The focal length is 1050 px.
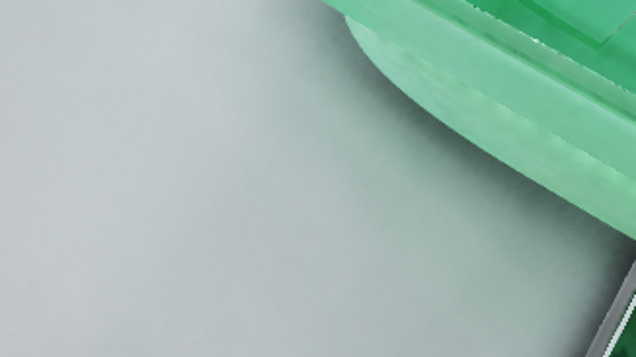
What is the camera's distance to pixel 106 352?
0.426 ft

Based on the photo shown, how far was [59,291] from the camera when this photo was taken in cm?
13.0

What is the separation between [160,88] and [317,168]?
0.90 inches

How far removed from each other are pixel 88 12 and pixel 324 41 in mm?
31

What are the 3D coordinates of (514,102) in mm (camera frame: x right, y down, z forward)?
(22, -8, 115)

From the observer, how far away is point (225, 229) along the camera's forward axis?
0.14 meters

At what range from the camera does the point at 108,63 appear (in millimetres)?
136

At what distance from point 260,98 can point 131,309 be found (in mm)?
32

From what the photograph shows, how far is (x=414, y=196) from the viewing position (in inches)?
5.66

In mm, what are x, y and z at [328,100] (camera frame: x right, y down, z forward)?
(2, -11, 143)

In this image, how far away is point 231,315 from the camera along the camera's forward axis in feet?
0.44

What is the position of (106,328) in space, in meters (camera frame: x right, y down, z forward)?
(-0.026, 0.018, 0.130)

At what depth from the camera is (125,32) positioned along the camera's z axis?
0.451ft

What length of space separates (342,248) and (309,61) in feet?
0.09

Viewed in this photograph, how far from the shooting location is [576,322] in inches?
5.77

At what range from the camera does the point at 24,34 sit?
0.440 ft
